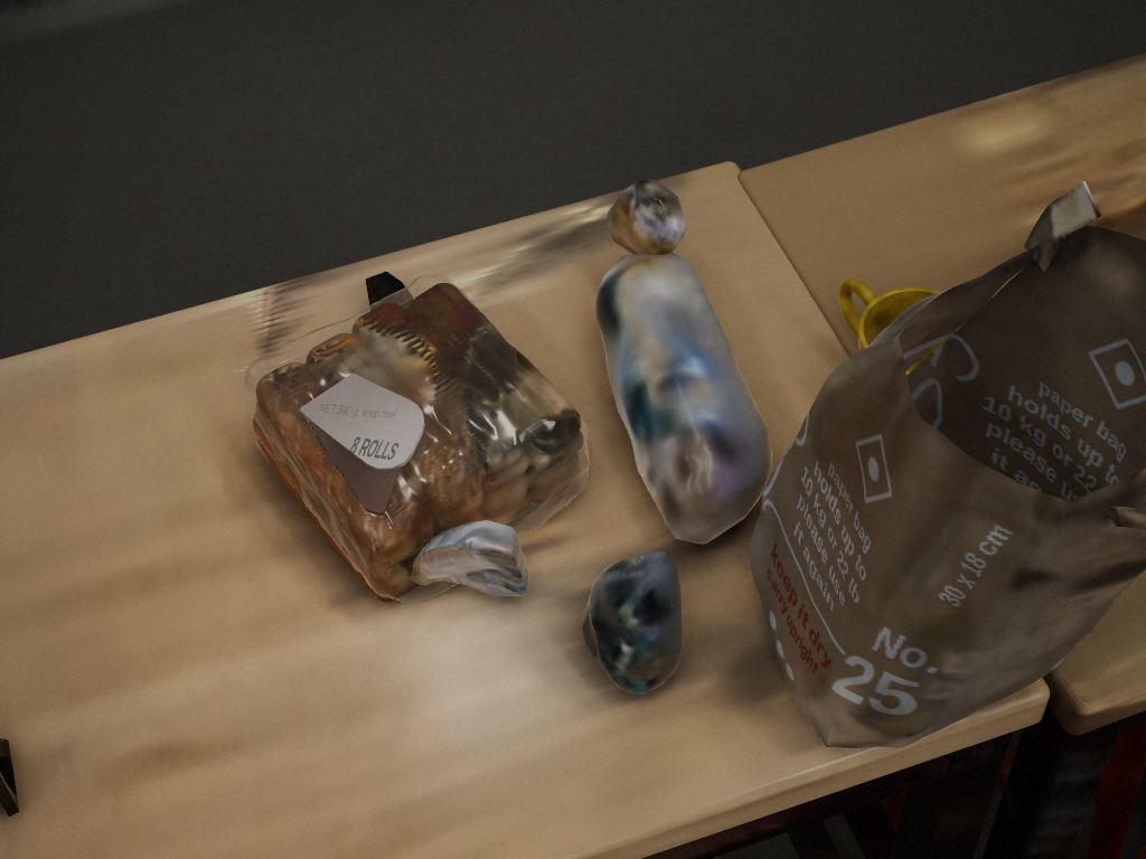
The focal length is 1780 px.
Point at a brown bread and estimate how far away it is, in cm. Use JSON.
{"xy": [488, 464], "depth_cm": 130.1}
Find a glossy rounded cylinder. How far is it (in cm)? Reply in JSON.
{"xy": [679, 350], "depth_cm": 136.7}
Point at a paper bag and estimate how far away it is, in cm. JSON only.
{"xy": [881, 547], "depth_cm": 108.2}
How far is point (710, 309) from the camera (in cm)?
142.6
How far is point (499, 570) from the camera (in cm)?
129.9
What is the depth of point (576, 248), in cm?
155.7
